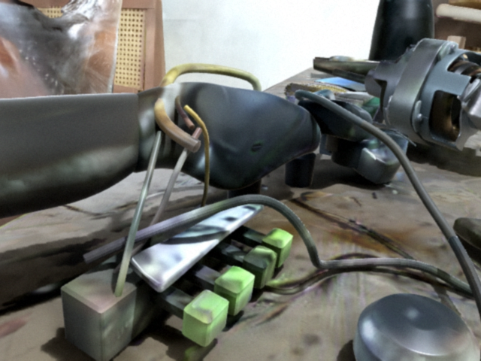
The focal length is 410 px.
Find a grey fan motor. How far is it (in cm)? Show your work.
Position in the image: (449, 86)
Endpoints: (422, 143), (440, 39)
Size in the image = sqrt((440 - 422)**2 + (143 - 39)**2) = 106 px
Actual size ~ 7.9 cm
Depth = focal length * actual size / size in the image = 410 * 7.9 / 106 = 30.6 cm
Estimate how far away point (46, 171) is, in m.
0.127
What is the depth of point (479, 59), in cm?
31.6
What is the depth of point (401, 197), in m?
0.251
